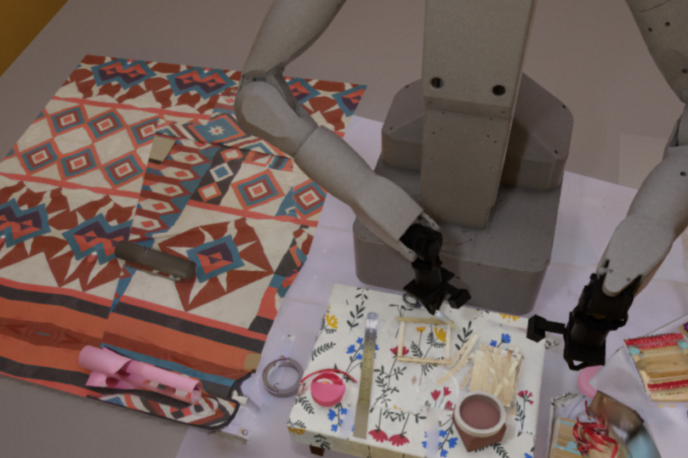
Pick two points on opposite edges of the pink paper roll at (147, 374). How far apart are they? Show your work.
Real size ≈ 34.6 cm
Edge pixels: (78, 362), (202, 384)
Apparent size = √((202 − 78)² + (384 − 362)²) = 126 px
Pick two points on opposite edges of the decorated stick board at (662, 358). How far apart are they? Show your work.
Real size ≈ 15.3 cm
Edge pixels: (651, 334), (683, 402)
Apparent size = √((683 − 651)² + (402 − 334)²) = 75 px
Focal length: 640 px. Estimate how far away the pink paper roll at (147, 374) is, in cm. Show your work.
Distance = focal length × real size / apparent size = 640 × 34.6 / 126 = 175.7 cm
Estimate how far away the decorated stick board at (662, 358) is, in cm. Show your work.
Distance = focal length × real size / apparent size = 640 × 15.3 / 75 = 130.6 cm
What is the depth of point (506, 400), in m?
1.35
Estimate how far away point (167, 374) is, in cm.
165.0
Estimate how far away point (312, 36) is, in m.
1.23
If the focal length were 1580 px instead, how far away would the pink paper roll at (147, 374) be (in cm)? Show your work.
Distance = focal length × real size / apparent size = 1580 × 34.6 / 126 = 433.9 cm
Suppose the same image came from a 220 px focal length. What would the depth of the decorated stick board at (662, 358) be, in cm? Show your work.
Distance = focal length × real size / apparent size = 220 × 15.3 / 75 = 44.9 cm
